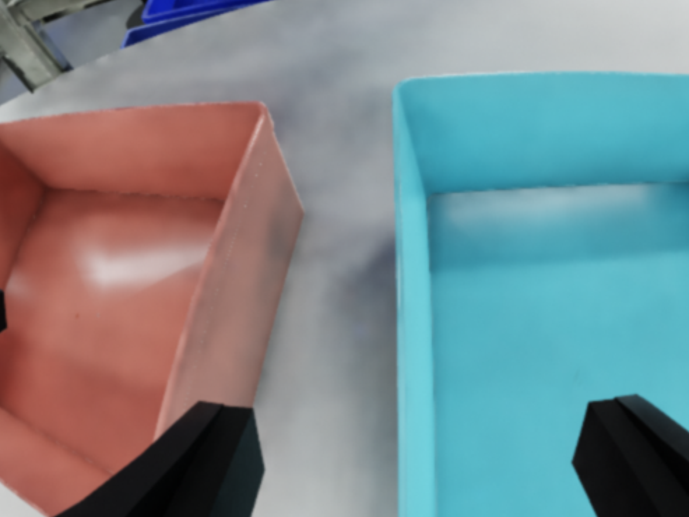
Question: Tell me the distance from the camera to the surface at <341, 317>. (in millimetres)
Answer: Its depth is about 280 mm.

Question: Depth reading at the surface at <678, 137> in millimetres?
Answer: It's roughly 222 mm from the lens.

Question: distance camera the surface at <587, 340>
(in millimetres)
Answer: Close to 235 mm.

